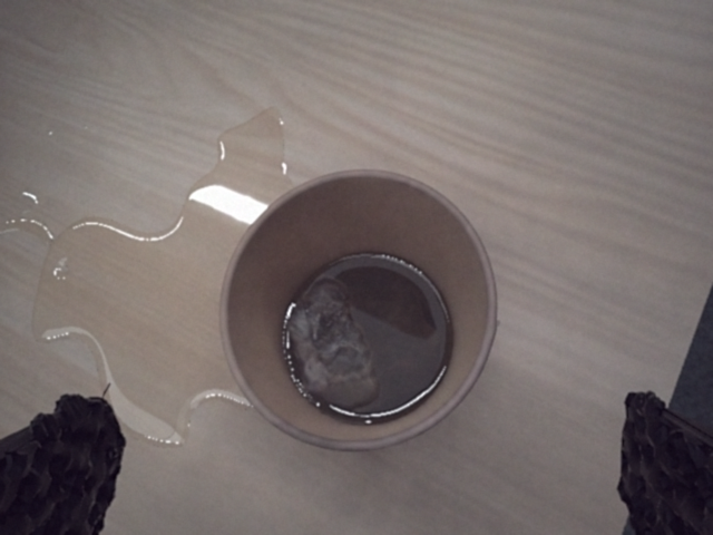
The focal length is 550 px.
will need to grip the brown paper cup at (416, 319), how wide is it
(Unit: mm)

About 72 mm.

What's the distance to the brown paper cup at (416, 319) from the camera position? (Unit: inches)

About 7.5 in.

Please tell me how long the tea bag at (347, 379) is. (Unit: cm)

About 4.4 cm.

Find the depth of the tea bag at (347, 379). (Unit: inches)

About 7.3 in.

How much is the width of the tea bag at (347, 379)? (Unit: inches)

About 0.9 in.

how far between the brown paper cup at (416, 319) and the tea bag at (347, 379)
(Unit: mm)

About 31 mm.

